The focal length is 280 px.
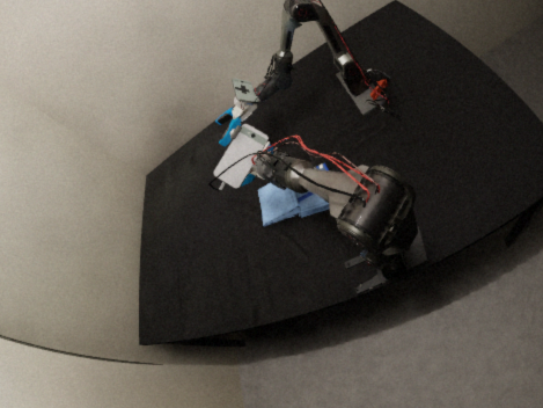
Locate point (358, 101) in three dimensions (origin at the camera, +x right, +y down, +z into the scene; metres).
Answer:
(0.328, -0.368, 0.941)

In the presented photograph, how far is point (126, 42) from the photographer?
37.97 inches

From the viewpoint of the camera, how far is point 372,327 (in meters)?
1.263

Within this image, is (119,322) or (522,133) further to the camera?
(119,322)

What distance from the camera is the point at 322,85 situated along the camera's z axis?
1.093 meters

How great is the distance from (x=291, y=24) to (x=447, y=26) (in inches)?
48.34

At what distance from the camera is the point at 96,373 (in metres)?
0.821

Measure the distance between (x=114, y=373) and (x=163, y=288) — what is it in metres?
0.463

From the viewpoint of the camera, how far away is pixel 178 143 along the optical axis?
152.6 cm

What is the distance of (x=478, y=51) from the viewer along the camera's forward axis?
1.339 meters

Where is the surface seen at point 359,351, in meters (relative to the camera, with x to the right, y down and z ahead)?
(0.465, 0.750, 1.240)

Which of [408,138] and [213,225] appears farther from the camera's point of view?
[213,225]

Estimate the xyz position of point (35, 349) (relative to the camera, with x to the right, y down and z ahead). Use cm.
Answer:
(-83.0, 56.5, 65.1)

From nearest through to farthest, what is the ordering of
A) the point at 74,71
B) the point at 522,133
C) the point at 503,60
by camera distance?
the point at 522,133, the point at 74,71, the point at 503,60

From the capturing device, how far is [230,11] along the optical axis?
98.1cm

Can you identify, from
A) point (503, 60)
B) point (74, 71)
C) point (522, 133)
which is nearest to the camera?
point (522, 133)

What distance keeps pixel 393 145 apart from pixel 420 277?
2.558 feet

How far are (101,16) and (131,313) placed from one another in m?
1.366

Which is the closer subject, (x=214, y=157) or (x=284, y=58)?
(x=284, y=58)

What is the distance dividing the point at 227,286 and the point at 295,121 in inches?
27.46

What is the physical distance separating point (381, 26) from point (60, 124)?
5.728ft

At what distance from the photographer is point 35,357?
0.634m

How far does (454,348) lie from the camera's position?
3.246 feet
